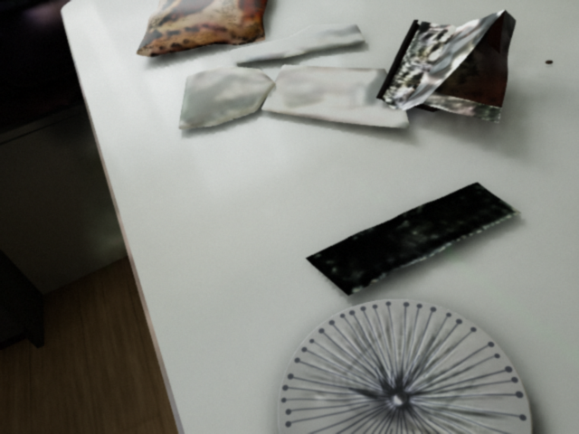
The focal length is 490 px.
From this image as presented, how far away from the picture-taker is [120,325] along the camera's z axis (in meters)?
1.229

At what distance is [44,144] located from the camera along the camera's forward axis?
113.1 centimetres

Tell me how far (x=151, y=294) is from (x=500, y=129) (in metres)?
0.249

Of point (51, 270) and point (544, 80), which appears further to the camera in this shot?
point (51, 270)

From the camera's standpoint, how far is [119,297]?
1.299 m

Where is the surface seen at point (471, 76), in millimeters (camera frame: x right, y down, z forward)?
(127, -98, 341)

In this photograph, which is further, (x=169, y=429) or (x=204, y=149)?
(x=169, y=429)

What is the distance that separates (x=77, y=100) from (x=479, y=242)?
1.079m

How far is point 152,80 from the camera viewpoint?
0.492 meters

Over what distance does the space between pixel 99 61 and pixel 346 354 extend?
0.476 meters

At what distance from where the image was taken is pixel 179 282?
0.939 ft

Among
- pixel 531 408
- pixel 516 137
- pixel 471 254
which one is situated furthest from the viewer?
pixel 516 137

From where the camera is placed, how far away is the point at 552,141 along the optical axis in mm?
309

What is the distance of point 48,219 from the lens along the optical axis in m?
1.241

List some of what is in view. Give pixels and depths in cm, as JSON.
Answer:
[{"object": "crumpled shiny packet", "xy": [435, 80], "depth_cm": 35.5}, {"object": "white wrapper", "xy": [210, 107], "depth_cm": 41.2}, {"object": "angular white-grey wrapper", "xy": [323, 42], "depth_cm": 46.4}, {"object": "black strip", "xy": [377, 252], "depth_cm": 26.8}, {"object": "flat white-grey sheet", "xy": [345, 93], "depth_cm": 39.2}]

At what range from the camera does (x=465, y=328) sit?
0.722 feet

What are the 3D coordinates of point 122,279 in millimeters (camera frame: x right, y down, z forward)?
(-460, 173, 1345)

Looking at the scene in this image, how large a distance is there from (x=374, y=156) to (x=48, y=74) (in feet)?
3.127
